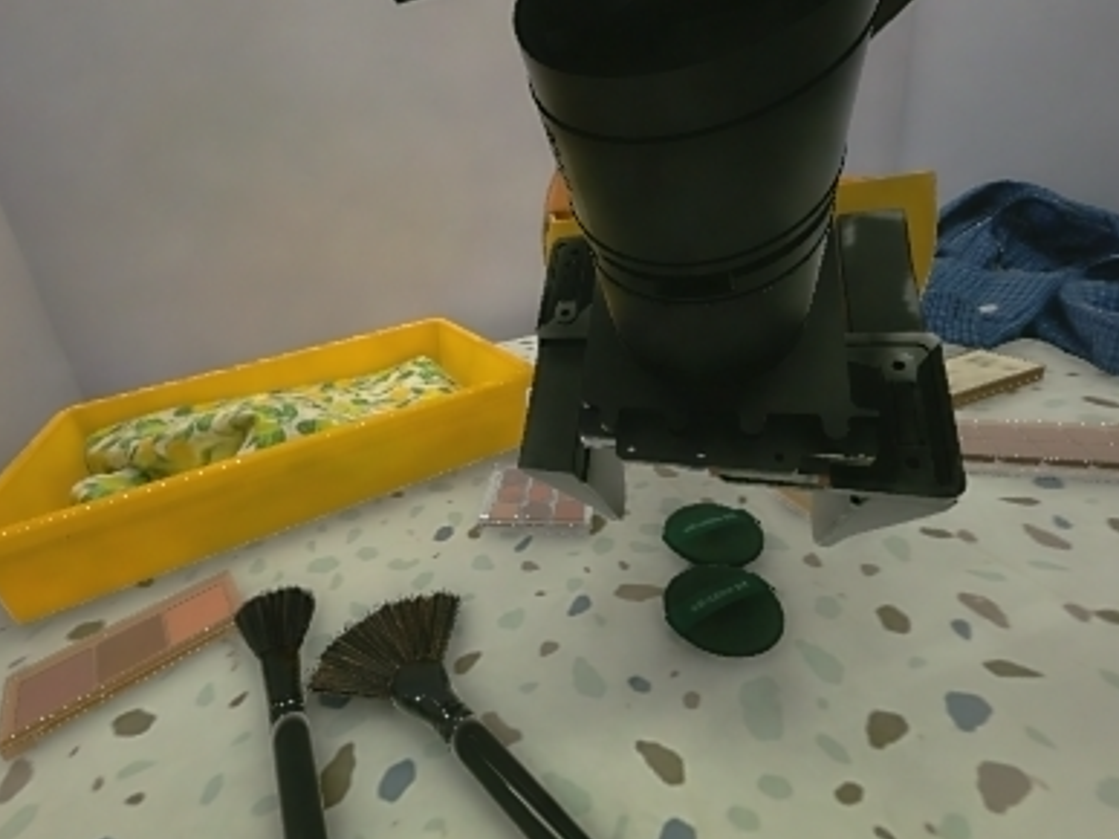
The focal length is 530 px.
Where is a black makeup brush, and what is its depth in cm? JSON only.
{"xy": [307, 837], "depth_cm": 17.2}
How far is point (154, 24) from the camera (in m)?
0.545
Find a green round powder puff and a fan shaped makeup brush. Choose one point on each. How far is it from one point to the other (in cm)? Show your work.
Green round powder puff: pixel (695, 603), depth ~ 24.4 cm
Fan shaped makeup brush: pixel (420, 681), depth ~ 22.0 cm
Offset across the image ~ 12.6 cm
Depth offset = 24.4 - 22.0 = 2.4 cm
Distance = sqrt(offset across the image**2 + depth offset**2) = sqrt(12.6**2 + 2.4**2) = 12.8 cm
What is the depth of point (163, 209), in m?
0.594
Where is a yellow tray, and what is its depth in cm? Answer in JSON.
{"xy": [111, 539], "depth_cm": 31.4}
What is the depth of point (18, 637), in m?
0.300
